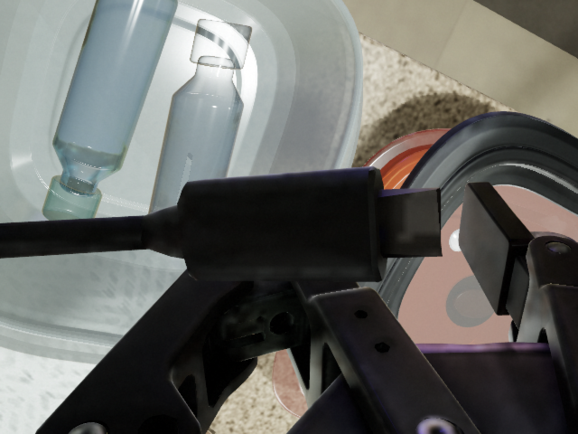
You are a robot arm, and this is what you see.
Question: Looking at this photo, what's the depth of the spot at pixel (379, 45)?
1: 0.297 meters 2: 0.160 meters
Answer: 1

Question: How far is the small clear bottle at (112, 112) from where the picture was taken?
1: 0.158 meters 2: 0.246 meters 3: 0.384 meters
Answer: 2

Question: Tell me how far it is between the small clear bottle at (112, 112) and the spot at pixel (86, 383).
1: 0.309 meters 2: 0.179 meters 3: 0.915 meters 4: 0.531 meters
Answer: 2

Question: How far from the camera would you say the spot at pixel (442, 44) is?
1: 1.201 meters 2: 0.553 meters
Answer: 1

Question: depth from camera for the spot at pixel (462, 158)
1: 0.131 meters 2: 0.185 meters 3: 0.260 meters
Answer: 3

